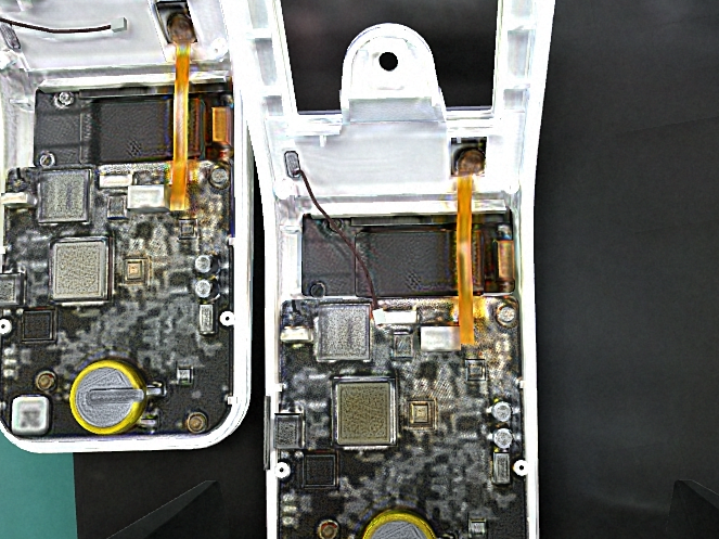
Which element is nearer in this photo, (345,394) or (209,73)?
(345,394)

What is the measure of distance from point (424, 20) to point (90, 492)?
0.577 feet

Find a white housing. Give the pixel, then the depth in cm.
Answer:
(369, 276), 15.5 cm

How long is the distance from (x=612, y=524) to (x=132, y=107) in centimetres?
18.5

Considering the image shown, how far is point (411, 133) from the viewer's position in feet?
0.501

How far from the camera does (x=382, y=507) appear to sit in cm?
14.6

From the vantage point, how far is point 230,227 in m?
0.166

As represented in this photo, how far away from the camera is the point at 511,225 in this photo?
0.527ft

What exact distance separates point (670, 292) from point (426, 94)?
0.305 ft

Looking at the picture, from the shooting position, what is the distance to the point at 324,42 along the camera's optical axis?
18.3cm

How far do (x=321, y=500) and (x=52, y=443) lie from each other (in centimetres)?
7.9

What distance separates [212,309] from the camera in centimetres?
16.0

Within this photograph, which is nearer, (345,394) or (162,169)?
(345,394)

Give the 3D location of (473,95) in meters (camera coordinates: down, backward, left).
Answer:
(-0.053, -0.175, -0.036)

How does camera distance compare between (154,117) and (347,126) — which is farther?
(154,117)

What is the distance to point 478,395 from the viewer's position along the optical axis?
149 millimetres

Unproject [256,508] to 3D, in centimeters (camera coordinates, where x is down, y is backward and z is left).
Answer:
(7.0, -16.3, 3.0)

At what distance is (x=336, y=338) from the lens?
155 mm
